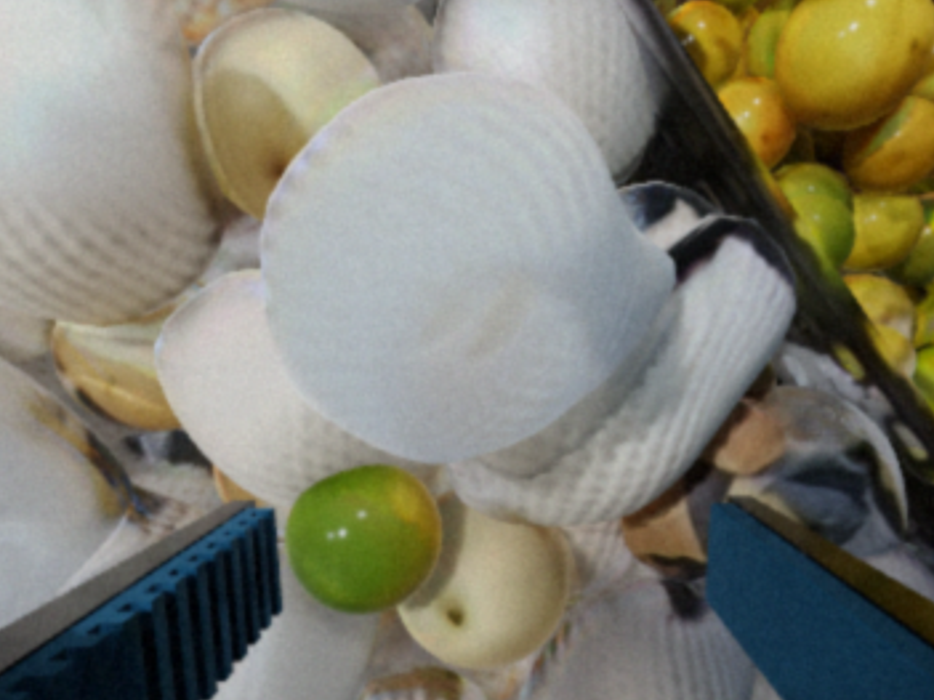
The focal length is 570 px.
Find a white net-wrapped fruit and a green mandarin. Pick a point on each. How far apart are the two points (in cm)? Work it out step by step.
White net-wrapped fruit: pixel (389, 270), depth ≈ 11.8 cm
Green mandarin: pixel (381, 507), depth ≈ 19.6 cm
Offset in the image plane ≈ 6.2 cm
Depth offset = 19.6 - 11.8 = 7.8 cm
Distance = √(offset in the image plane² + depth offset²) = √(6.2² + 7.8²) = 10.0 cm
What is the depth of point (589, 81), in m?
0.214
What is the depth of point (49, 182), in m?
0.162
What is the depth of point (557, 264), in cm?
12.1
